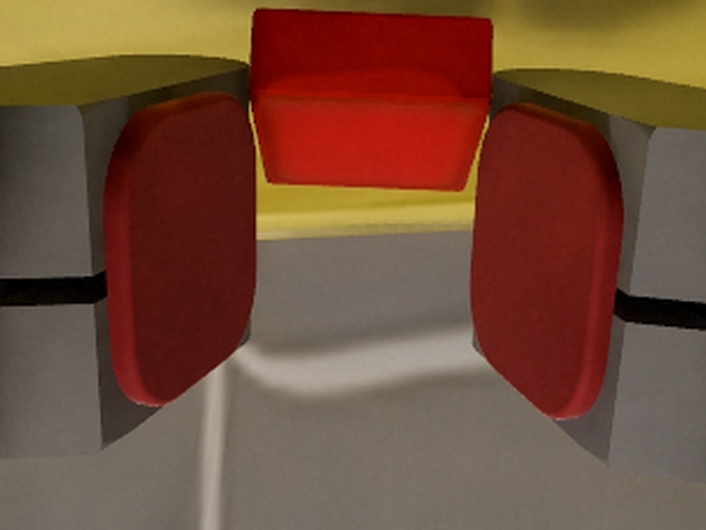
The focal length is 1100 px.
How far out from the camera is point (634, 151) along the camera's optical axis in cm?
10.2

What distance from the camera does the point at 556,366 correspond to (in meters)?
0.113

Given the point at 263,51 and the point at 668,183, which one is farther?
the point at 263,51

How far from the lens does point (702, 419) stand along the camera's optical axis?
0.105 meters

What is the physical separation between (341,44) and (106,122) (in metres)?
0.038

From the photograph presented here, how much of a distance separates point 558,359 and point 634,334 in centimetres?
1.0

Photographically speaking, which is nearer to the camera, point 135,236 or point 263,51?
point 135,236

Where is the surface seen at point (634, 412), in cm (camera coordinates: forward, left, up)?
(10.6, -2.7, -1.4)

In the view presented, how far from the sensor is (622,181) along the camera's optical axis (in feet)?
0.341

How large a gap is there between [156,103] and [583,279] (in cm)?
4.6

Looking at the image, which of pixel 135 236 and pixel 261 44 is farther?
pixel 261 44

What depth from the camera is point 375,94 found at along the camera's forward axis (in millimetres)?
130

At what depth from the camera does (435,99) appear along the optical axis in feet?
0.427

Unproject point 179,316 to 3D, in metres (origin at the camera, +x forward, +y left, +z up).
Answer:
(0.116, 0.018, -0.005)

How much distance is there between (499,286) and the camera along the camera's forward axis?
0.414 ft

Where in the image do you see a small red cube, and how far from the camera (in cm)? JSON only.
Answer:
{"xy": [382, 69], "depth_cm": 13.1}

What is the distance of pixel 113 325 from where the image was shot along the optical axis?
10.7cm

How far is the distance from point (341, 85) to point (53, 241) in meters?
0.043
